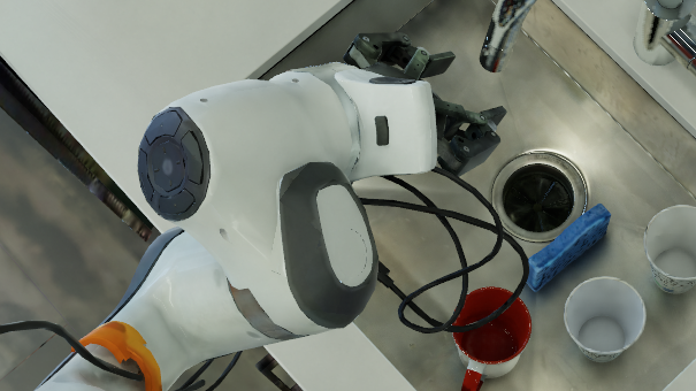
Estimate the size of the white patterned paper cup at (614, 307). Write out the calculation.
Physical size ≈ 8.9 cm
Edges: (572, 339), (637, 291)
Apparent size = sqrt((637 - 572)^2 + (339 - 291)^2) = 81 px
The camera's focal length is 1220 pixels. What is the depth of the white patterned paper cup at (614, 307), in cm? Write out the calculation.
Distance from the camera = focal length * physical size / apparent size = 1220 * 8.9 / 81 = 134.0 cm
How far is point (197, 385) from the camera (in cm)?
94.2
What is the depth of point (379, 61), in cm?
101.1
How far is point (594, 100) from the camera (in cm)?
151.0
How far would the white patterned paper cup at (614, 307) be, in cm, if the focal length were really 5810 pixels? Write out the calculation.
Distance from the camera = focal length * physical size / apparent size = 5810 * 8.9 / 81 = 638.4 cm
